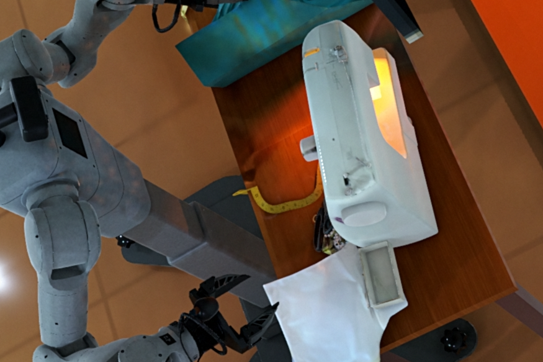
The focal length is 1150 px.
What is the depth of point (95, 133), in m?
2.295
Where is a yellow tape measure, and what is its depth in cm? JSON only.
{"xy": [272, 209], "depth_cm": 237.5}
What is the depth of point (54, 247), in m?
2.018
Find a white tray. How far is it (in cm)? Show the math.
Pixel: (383, 277)
Edges: (374, 244), (388, 305)
Size in the image = sqrt((388 - 374)**2 + (305 - 244)**2) = 63 px
Physical size ~ 12.0 cm
Distance from the camera = focal length * physical size / size in the image = 1150 * 12.0 / 63 = 219.0 cm
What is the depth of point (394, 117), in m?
2.215
